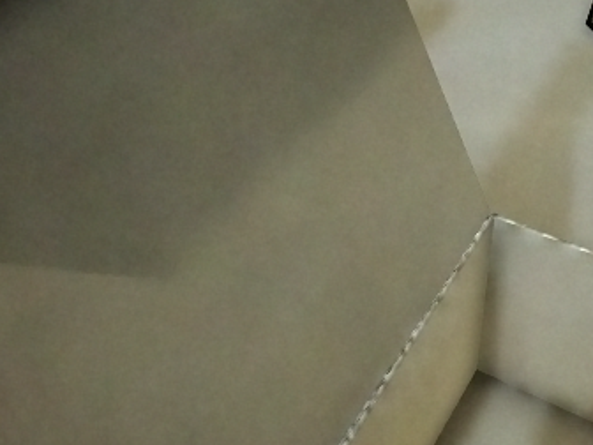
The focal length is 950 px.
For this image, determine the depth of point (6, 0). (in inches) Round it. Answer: Point (6, 0) sits about 6 in away.
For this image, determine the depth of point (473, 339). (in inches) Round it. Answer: Point (473, 339) sits about 11 in away.
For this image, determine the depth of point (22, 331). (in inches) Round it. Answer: Point (22, 331) sits about 6 in away.
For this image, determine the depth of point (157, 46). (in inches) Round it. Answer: Point (157, 46) sits about 7 in away.
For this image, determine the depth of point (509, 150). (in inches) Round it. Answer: Point (509, 150) sits about 15 in away.
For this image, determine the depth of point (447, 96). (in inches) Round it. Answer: Point (447, 96) sits about 16 in away.
